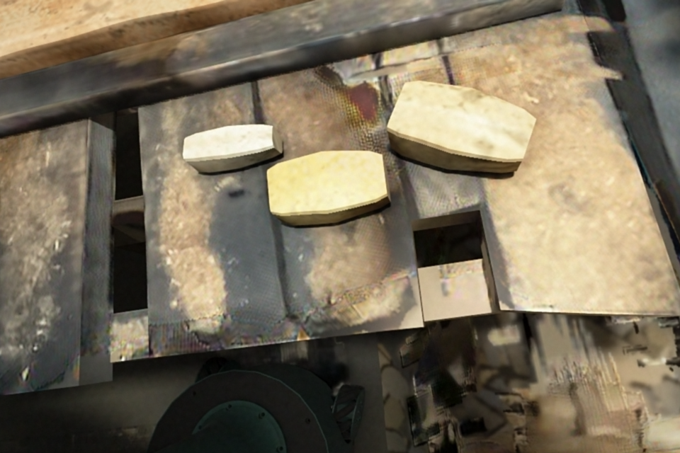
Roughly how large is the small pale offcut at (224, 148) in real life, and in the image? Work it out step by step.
Actual size: about 6.5 cm
Edges: (183, 155), (281, 139)
Apparent size = sqrt((281 - 183)^2 + (155 - 139)^2) = 99 px
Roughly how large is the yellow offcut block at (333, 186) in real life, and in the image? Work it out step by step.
Actual size: about 7.3 cm
Edges: (268, 193), (388, 181)
Apparent size = sqrt((388 - 268)^2 + (193 - 181)^2) = 121 px
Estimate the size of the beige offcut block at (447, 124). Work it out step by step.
Actual size: about 8.0 cm
Edges: (393, 108), (526, 149)
Apparent size = sqrt((526 - 393)^2 + (149 - 108)^2) = 139 px
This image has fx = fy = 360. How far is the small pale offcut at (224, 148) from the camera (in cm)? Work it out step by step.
Depth = focal length * actual size / apparent size = 360 * 6.5 / 99 = 23.6 cm
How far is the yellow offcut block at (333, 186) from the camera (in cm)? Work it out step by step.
Depth = focal length * actual size / apparent size = 360 * 7.3 / 121 = 21.7 cm
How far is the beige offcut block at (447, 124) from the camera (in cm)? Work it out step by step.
Depth = focal length * actual size / apparent size = 360 * 8.0 / 139 = 20.7 cm
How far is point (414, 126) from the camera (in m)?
0.212
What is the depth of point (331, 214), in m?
0.219
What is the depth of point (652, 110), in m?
0.224
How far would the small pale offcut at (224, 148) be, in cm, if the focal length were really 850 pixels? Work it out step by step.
Depth = focal length * actual size / apparent size = 850 * 6.5 / 99 = 55.8 cm
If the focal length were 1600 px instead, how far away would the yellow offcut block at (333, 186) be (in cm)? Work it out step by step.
Depth = focal length * actual size / apparent size = 1600 * 7.3 / 121 = 96.5 cm
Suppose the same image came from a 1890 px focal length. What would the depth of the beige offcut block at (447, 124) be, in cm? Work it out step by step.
Depth = focal length * actual size / apparent size = 1890 * 8.0 / 139 = 108.8 cm
